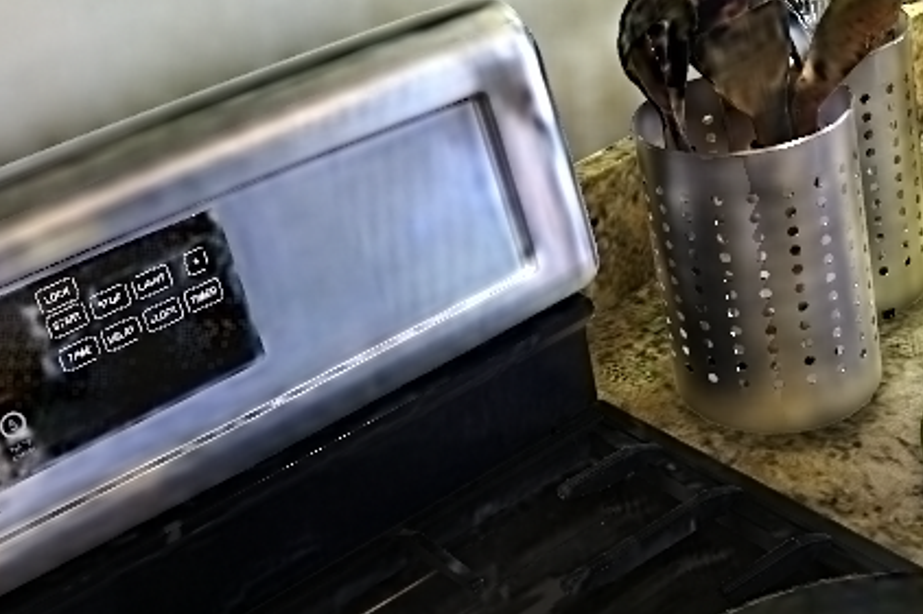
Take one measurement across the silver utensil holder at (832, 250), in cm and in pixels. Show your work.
Physical size ~ 11.6 cm
Opposite edges: (655, 264), (868, 242)
Size in pixels = sqrt((868 - 655)**2 + (264 - 242)**2) = 214 px
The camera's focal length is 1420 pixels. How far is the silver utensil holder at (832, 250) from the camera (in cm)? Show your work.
Depth = focal length * physical size / size in pixels = 1420 * 11.6 / 214 = 77.0 cm
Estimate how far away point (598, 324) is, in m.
0.981
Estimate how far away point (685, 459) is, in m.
0.780
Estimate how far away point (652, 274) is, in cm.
100.9
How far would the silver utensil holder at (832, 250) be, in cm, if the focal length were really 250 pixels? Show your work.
Depth = focal length * physical size / size in pixels = 250 * 11.6 / 214 = 13.6 cm
